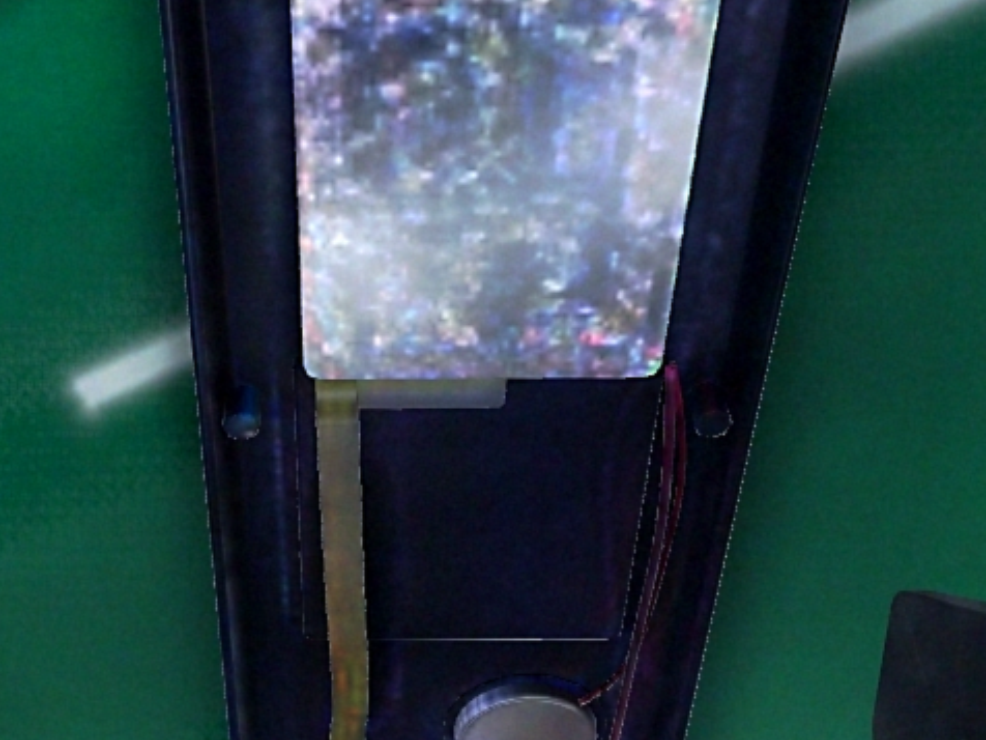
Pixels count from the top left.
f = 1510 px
Input: tool tip to the surface at [674, 233], distance please
Measure in centimetres. Tell me briefly.
Output: approx 4.6 cm
Input: Estimate the straight-line distance from the gripper tips to the surface at [481, 171]. Measure in centimetres. Tell me briefly.
Output: Distance is 4.4 cm.
Input: distance from fingertips to the surface at [170, 598] (centimetres)? Tell me briefly.
Output: The gap is 6.1 cm.
